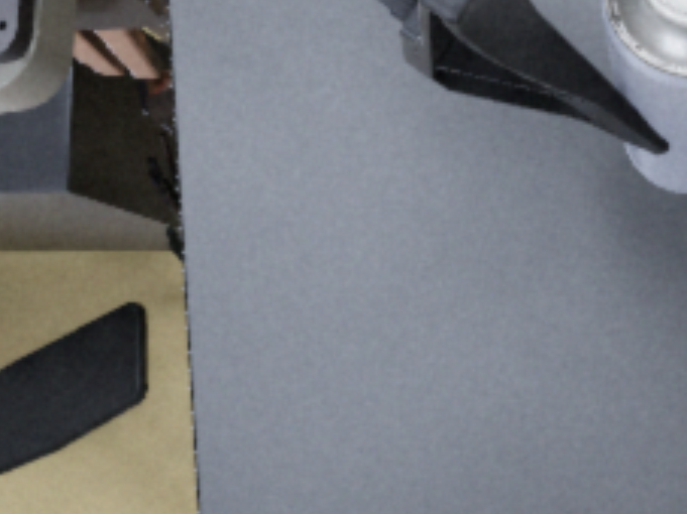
The surface at (192, 188) is farther from the camera than the white can seen at (676, 16) by 27.5 centimetres.
Of the surface at (180, 158) and the surface at (612, 439), the one in front from the camera's view is the surface at (612, 439).
Between the surface at (86, 430) and the surface at (588, 167), the one more in the foreground is the surface at (588, 167).
distance from the surface at (588, 167) to the white can seen at (676, 16) is roughly 21.0 centimetres
